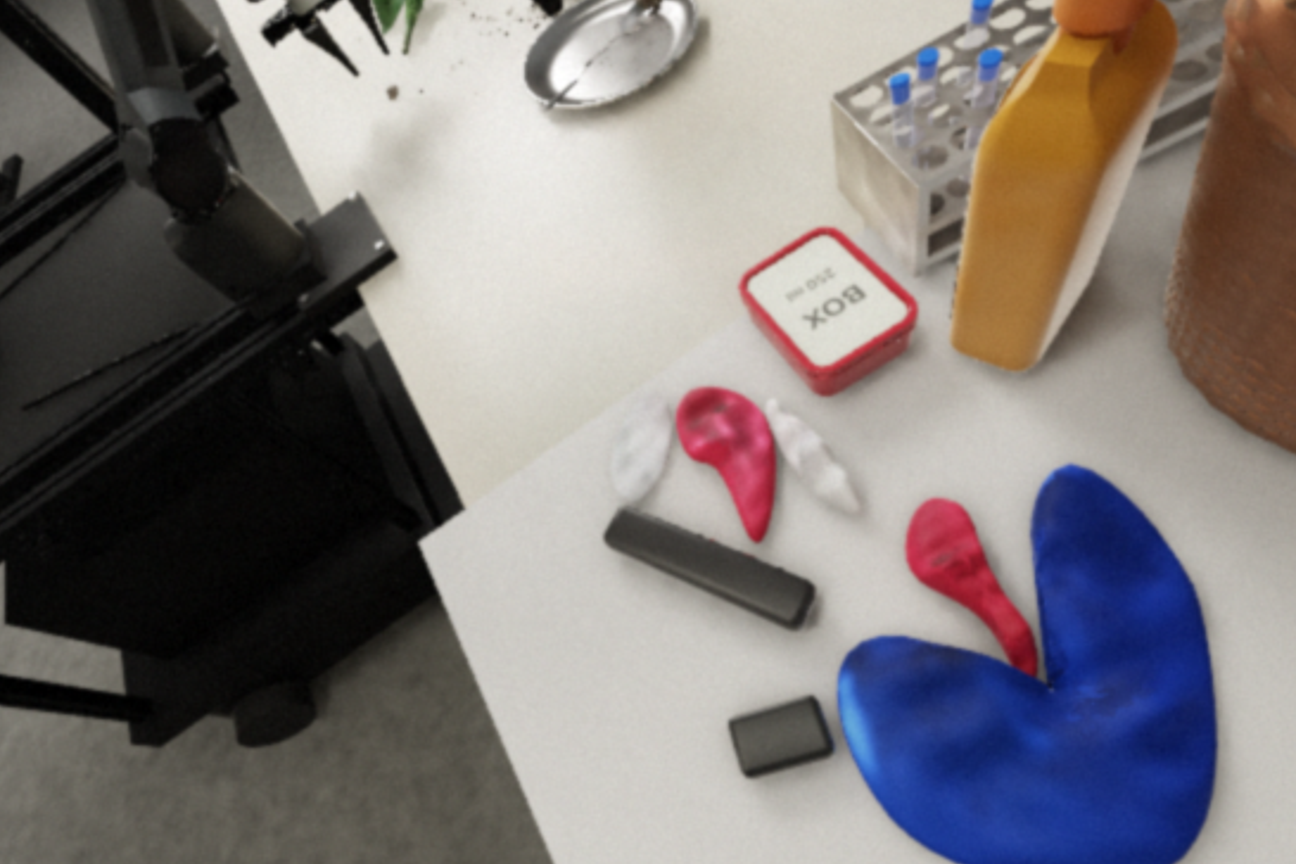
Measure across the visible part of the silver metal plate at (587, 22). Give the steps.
Physical size ≈ 20.2 cm
Opposite edges: (525, 87), (695, 2)
Apparent size = √((695 − 525)² + (87 − 2)²) = 190 px
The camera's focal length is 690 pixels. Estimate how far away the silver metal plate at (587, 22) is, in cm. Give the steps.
Distance = focal length × physical size / apparent size = 690 × 20.2 / 190 = 73.4 cm
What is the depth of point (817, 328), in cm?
46.3
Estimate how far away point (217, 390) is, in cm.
73.0
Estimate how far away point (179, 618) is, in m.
1.161
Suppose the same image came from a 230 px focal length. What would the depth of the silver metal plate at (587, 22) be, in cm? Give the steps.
Distance = focal length × physical size / apparent size = 230 × 20.2 / 190 = 24.5 cm
